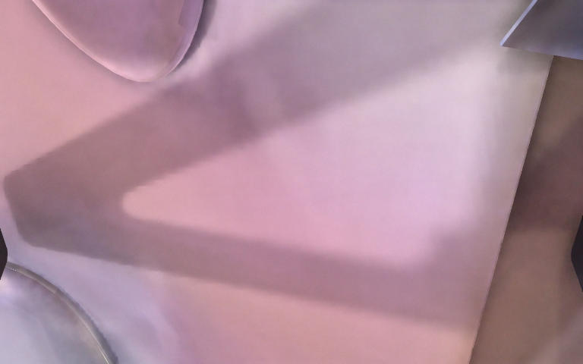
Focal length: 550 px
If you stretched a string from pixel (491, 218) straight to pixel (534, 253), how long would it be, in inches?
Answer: about 1.4 inches
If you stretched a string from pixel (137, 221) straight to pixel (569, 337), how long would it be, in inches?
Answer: about 3.5 inches
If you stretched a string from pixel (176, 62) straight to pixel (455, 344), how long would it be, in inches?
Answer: about 2.4 inches
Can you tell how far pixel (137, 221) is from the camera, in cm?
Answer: about 9.1 centimeters
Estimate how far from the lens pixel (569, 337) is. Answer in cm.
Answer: about 11.5 centimeters
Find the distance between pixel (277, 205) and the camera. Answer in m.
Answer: about 0.083 meters
